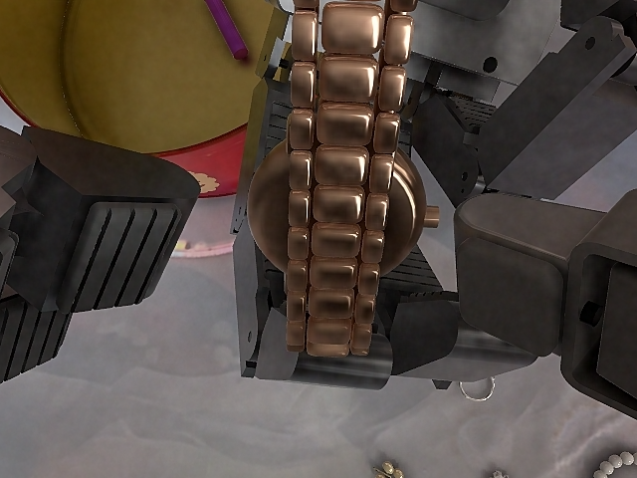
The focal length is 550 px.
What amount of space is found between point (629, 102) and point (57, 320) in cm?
14.1

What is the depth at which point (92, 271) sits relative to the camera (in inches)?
3.29

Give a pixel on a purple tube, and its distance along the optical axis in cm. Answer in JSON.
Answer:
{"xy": [215, 10], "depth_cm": 39.7}

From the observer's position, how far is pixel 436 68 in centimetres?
19.7

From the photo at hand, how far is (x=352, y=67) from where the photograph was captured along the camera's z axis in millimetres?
77

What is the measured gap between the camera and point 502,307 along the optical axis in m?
0.096

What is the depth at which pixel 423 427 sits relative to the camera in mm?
333

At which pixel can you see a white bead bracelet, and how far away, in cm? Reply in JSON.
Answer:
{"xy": [609, 466], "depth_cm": 30.4}

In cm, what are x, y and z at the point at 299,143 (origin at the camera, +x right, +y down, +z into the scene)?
(-0.3, -1.4, 8.4)

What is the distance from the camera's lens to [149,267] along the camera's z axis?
92mm

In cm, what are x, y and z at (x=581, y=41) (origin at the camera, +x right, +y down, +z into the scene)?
(6.3, -4.7, 13.4)

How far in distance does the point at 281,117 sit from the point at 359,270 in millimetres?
94

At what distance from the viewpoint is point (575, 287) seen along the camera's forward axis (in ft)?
0.283

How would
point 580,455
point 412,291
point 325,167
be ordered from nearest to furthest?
point 325,167 → point 412,291 → point 580,455

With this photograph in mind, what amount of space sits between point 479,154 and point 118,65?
34.2 centimetres

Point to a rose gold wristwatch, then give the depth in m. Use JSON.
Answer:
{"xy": [370, 207], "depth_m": 0.090}

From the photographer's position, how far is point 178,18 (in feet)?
1.369

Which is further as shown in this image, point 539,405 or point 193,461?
point 193,461

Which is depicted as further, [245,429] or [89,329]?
[89,329]

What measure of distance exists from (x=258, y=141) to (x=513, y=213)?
10.0 cm
